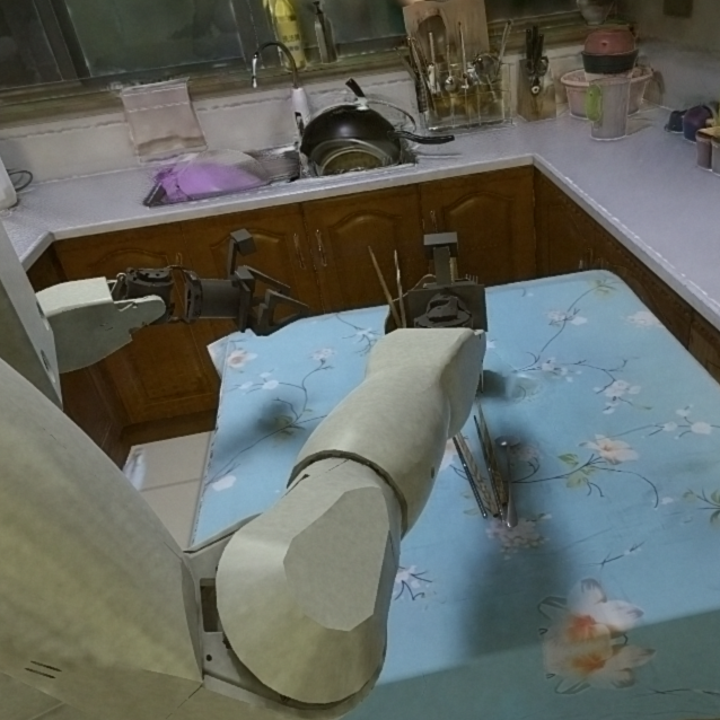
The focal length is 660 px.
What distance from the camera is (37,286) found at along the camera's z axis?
1.922 m

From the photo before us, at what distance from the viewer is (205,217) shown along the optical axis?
1.996 metres

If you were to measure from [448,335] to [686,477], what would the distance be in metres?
0.426

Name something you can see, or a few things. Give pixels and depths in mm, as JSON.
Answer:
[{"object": "wok", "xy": [321, 155], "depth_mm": 2010}, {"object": "jug", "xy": [614, 119], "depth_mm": 1904}, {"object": "utensil rack", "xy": [485, 112], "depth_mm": 2244}, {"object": "knife block", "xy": [536, 98], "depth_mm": 2193}]

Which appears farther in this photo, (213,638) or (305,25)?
(305,25)

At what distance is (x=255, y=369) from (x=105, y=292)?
381 millimetres

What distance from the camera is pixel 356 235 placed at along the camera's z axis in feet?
6.712

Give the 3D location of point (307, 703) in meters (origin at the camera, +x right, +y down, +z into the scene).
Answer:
(-0.024, 0.170, 0.339)

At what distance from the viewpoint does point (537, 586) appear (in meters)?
0.746

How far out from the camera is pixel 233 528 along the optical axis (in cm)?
38.4

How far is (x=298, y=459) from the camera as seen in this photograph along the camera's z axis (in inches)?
19.43

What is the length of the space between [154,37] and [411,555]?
225.3 centimetres

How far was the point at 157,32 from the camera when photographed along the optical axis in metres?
2.393

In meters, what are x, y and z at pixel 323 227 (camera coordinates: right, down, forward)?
(-0.106, -0.408, 2.026)

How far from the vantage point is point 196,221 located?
1.992m

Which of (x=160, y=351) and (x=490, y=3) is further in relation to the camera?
(x=490, y=3)

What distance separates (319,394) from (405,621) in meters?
0.479

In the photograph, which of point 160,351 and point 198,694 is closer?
point 198,694
